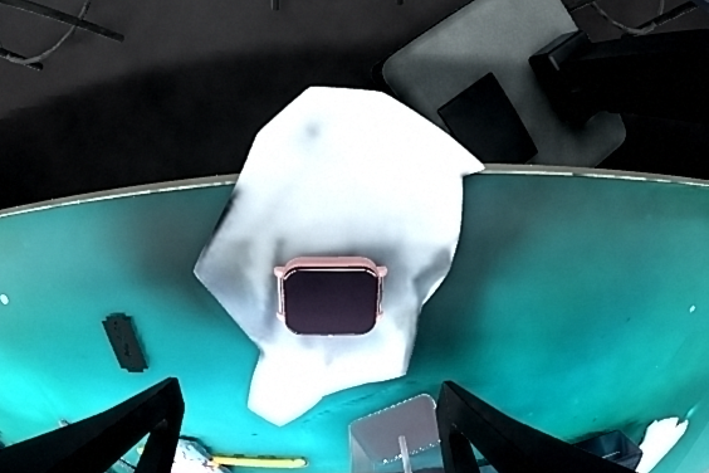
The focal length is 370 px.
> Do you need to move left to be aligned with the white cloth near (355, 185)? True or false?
false
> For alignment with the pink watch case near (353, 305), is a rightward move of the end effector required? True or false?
true
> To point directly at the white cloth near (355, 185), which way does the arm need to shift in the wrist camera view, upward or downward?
up
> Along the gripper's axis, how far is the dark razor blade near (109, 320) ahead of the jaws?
approx. 8.4cm
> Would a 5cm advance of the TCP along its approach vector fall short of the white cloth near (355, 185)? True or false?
true
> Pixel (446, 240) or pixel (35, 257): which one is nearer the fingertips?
pixel (446, 240)
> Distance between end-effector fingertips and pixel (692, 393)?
approx. 43.1cm
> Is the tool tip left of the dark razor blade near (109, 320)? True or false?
false
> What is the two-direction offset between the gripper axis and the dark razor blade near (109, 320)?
left: 12.4cm, down: 2.8cm
